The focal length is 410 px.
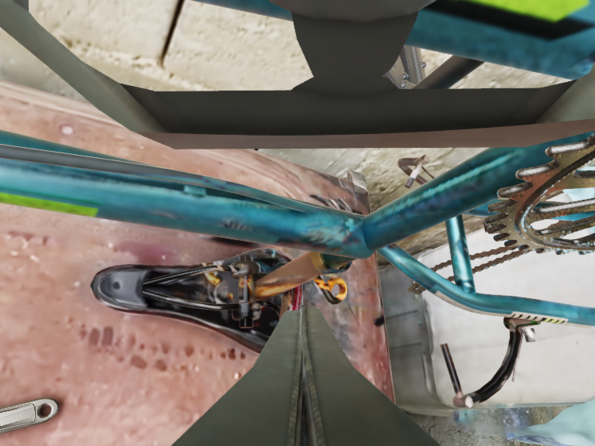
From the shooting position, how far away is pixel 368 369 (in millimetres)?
596

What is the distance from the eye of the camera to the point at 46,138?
1.620 ft

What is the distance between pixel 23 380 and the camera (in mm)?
398

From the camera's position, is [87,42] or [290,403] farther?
[87,42]

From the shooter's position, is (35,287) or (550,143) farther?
(35,287)

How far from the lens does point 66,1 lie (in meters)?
0.49

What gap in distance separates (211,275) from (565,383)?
75.9cm

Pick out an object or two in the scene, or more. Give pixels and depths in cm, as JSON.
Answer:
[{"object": "bike chain", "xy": [501, 261], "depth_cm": 60.0}, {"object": "adjustable wrench", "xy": [23, 416], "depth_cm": 38.2}]

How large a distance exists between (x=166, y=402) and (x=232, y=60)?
0.45 meters

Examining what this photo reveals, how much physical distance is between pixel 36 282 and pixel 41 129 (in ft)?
0.62

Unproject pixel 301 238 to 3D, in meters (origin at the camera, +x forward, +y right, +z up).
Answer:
(0.274, 0.003, -0.010)

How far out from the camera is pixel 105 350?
1.450 feet

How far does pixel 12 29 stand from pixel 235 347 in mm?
528

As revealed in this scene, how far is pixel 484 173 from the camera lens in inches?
8.57

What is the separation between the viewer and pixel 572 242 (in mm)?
199

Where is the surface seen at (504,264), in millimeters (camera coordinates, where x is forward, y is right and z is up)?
(982, 495, -99)

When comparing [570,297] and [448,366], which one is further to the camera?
[570,297]

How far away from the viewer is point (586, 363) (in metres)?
0.79
